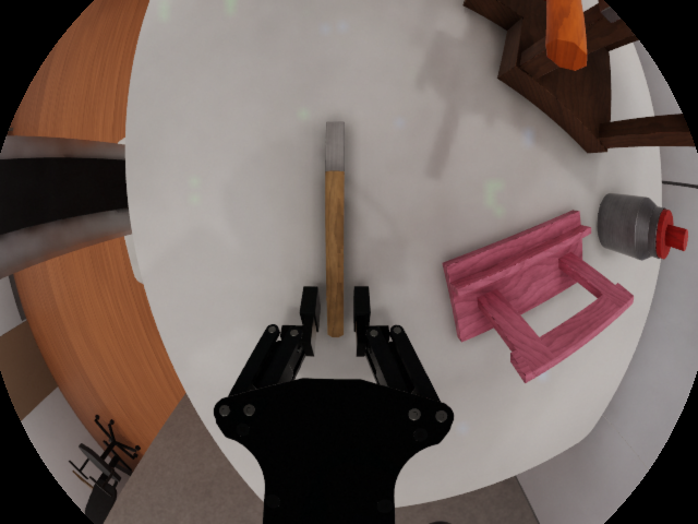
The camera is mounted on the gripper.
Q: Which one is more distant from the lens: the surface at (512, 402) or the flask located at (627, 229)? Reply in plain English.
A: Of the surface at (512, 402) and the flask located at (627, 229), the more distant from the viewpoint is the surface at (512, 402).
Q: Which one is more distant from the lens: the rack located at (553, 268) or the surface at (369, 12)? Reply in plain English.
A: Of the rack located at (553, 268) and the surface at (369, 12), the more distant from the viewpoint is the rack located at (553, 268).
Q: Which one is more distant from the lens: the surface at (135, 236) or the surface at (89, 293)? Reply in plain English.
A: Of the surface at (135, 236) and the surface at (89, 293), the more distant from the viewpoint is the surface at (89, 293).
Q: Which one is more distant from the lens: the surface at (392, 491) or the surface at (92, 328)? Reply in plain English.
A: Of the surface at (392, 491) and the surface at (92, 328), the more distant from the viewpoint is the surface at (92, 328).
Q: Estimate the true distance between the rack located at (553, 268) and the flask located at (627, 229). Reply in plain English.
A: The flask located at (627, 229) lies at a distance from the rack located at (553, 268) of about 79 mm.
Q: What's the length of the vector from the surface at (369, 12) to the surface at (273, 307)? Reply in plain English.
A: distance from the surface at (369, 12) to the surface at (273, 307) is roughly 207 mm
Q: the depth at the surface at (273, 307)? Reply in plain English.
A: The camera's distance to the surface at (273, 307) comes out to 156 mm.
